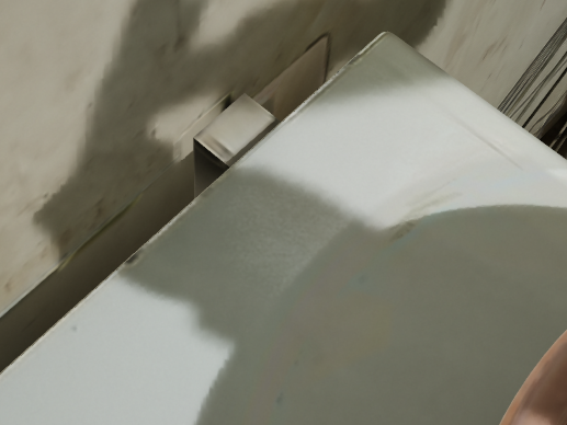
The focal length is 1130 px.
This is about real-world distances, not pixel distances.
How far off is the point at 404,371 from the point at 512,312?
0.268 ft

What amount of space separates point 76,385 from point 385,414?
0.184 metres

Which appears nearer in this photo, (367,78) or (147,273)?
(147,273)

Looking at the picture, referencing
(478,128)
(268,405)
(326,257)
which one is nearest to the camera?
(268,405)

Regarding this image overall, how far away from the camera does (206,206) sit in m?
0.730

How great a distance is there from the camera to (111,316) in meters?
0.688

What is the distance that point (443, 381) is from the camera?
68.0cm

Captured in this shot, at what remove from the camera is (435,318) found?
0.700m

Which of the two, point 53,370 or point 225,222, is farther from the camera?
point 225,222

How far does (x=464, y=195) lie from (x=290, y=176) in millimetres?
116

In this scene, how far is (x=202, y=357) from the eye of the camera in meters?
0.678

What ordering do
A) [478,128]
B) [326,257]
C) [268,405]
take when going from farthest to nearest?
[478,128] → [326,257] → [268,405]

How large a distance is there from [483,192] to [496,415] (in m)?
0.155

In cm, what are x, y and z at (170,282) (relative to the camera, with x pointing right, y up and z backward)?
(-7.0, -4.3, -70.2)

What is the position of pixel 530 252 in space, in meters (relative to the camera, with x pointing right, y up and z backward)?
(0.159, -0.026, -0.727)

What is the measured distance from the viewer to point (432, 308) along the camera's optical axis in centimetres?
70.3

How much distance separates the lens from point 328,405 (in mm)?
668

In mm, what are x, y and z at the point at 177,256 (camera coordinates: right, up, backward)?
(-67, -28, -711)

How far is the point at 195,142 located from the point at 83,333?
16.2 cm

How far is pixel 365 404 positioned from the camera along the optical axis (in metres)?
0.670

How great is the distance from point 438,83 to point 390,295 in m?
0.169

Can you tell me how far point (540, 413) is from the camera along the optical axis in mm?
494

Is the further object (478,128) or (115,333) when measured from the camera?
(478,128)
